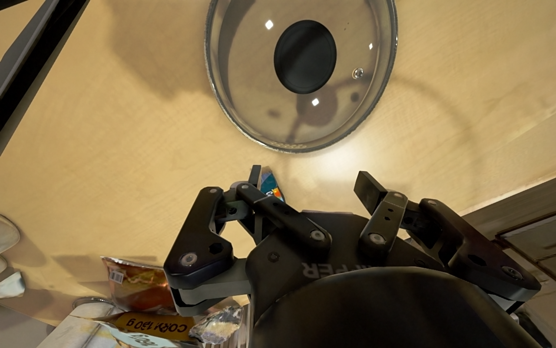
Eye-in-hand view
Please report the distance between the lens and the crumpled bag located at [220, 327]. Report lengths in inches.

approximately 15.9 inches

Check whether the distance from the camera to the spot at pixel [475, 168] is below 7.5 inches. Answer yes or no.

no

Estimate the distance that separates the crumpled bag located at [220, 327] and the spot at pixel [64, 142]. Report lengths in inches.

approximately 18.2 inches

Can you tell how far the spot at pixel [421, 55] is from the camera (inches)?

approximately 8.5 inches

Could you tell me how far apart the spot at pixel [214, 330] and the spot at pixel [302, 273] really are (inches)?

approximately 18.8 inches

